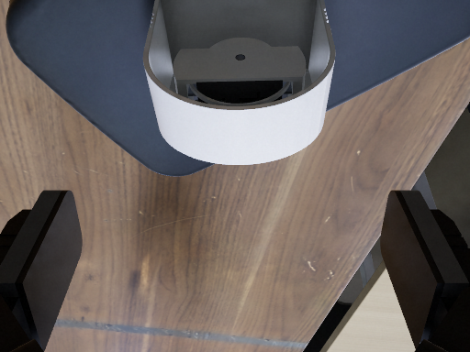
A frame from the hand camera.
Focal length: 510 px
Operator: Is the spot at pixel (384, 160) still farther away than 20 inches along the line the tool tip is pointing? Return a boolean.
Robot: False
Operator: Forward distance along the tool axis, fingertips to the spot at pixel (288, 154), in inches?
Robot: That'd be 2.5 inches.
Operator: The spot at pixel (288, 154) sideways from the fingers: how far, in inches?
Robot: Maybe 0.9 inches to the right.
Operator: How far ahead of your fingertips is the spot at pixel (266, 115), counting only the way the gripper faces, in inches?
Robot: Approximately 2.1 inches.
Operator: Identify whether the spot at pixel (384, 160) is left or right of the gripper in the image.
Robot: Right for the spot at pixel (384, 160).
Operator: To grab the spot at pixel (266, 115), do I steer left or right?
Robot: My answer: right.
